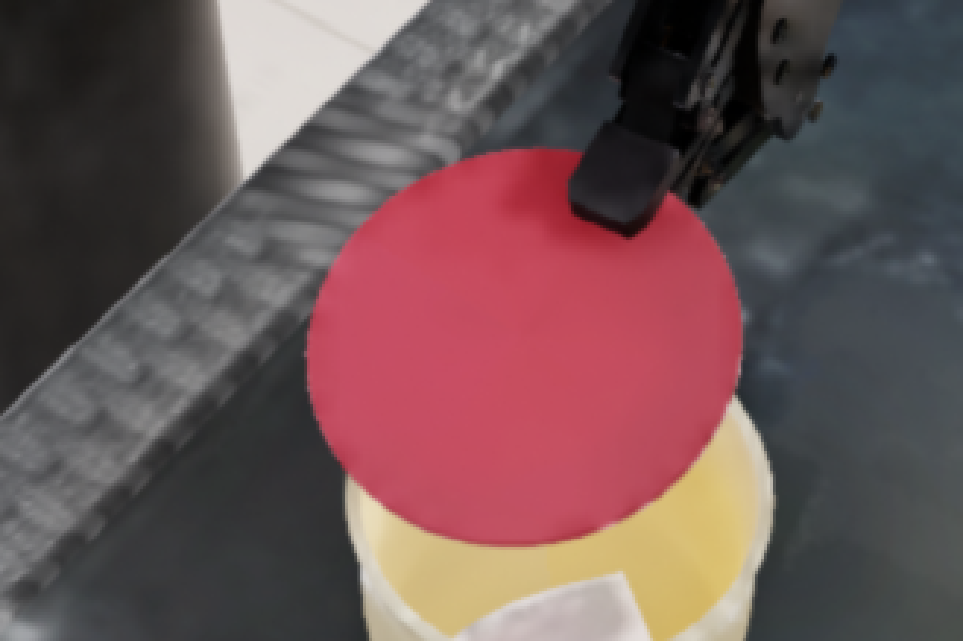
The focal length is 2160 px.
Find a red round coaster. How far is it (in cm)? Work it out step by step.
Position in the image: (478, 370)
Edge pixels: (307, 348), (743, 348)
Size in the image = 743 - 307 = 436 px
Physical size ≈ 8.9 cm
Depth = focal length · physical size / size in the image = 2160 · 8.9 / 436 = 44.1 cm
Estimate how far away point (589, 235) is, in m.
0.449
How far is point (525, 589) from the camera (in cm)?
53.9
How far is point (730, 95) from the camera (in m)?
0.473
